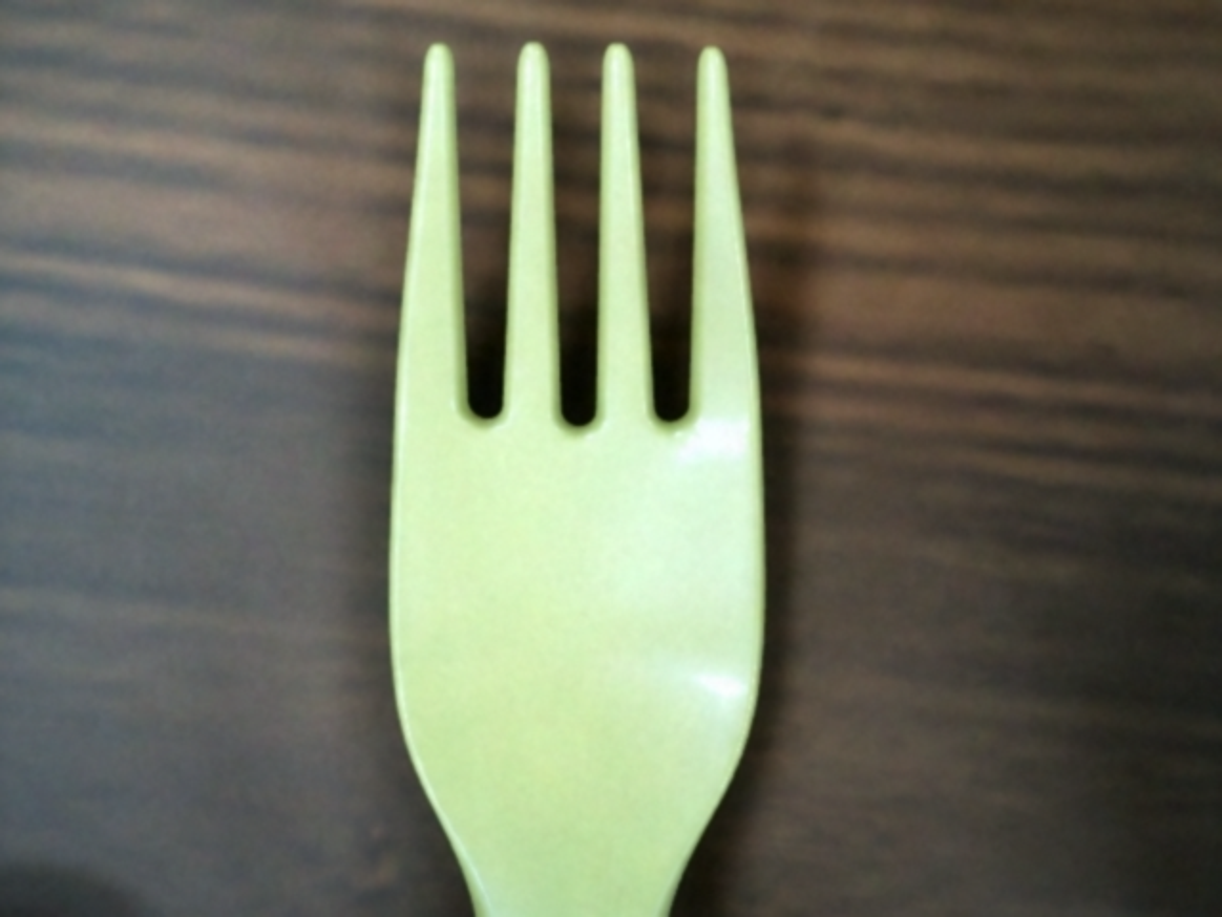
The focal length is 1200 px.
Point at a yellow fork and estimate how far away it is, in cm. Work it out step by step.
Pixel: (566, 770)
Endpoints: (393, 479), (761, 479)
Apparent size = 761 − 393 = 368 px
Physical size ≈ 2.4 cm
Depth = focal length × physical size / apparent size = 1200 × 2.4 / 368 = 7.8 cm
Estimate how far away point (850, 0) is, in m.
0.078
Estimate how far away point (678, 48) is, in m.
0.079
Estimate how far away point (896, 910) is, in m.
0.090
